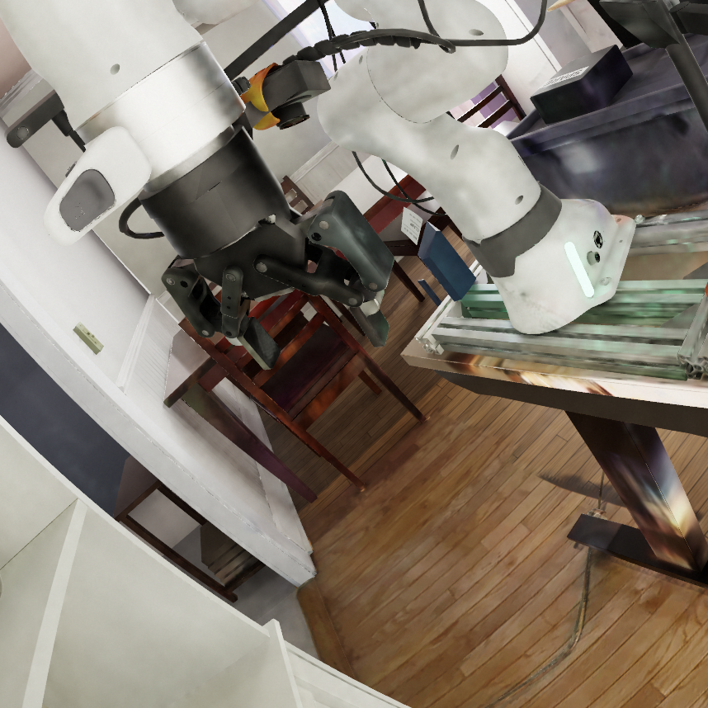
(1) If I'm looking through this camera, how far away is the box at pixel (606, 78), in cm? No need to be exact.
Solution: 69 centimeters
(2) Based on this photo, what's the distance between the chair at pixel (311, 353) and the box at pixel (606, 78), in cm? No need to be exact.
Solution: 168 centimeters
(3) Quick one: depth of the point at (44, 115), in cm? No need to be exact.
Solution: 69 centimeters
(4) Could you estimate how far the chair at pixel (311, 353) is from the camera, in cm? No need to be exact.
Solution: 222 centimeters
